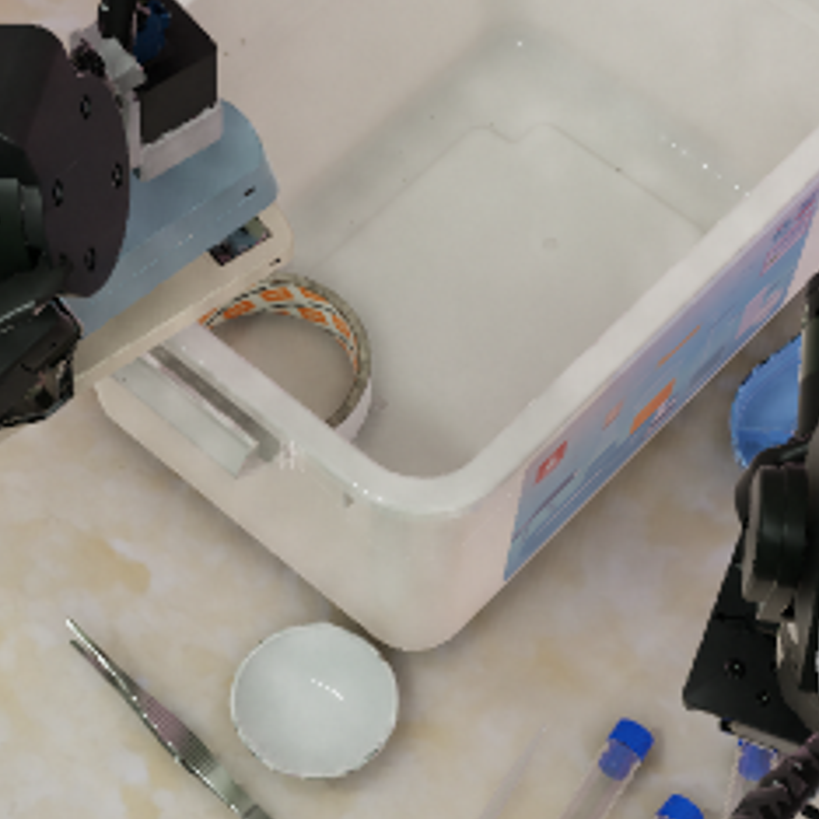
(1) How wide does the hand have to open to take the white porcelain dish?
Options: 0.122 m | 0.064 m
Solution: 0.064 m
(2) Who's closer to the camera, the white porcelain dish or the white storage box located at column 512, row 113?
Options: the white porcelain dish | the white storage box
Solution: the white porcelain dish
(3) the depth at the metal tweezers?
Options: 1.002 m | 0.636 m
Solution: 1.002 m
